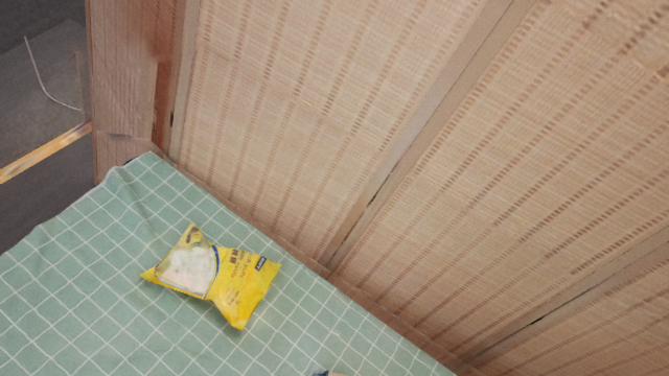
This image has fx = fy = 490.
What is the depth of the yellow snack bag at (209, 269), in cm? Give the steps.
True span ≈ 21.6 cm
Edges: (171, 249), (262, 298)
Span in pixels = √((262 − 171)² + (298 − 249)²) = 103 px
Depth = focal length × true span / span in pixels = 490 × 21.6 / 103 = 102.8 cm
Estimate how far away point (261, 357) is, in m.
1.006
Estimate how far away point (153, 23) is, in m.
1.052
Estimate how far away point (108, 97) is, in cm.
146.1
